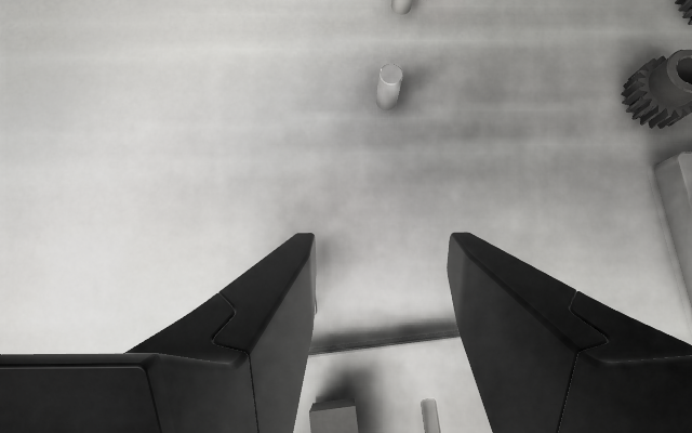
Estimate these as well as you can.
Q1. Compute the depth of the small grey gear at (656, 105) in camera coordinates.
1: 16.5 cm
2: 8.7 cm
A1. 1: 16.5 cm

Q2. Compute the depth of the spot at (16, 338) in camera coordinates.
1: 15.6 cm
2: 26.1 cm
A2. 1: 15.6 cm

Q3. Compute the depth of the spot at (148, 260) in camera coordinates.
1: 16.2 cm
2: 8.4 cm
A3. 1: 16.2 cm

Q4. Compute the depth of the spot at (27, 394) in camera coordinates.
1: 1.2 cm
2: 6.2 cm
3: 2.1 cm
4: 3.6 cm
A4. 4: 3.6 cm

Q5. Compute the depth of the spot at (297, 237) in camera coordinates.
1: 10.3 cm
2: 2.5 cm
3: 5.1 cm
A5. 1: 10.3 cm

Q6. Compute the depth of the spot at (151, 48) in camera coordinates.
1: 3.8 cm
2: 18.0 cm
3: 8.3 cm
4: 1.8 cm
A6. 2: 18.0 cm

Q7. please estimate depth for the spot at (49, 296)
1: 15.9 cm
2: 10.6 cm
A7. 1: 15.9 cm

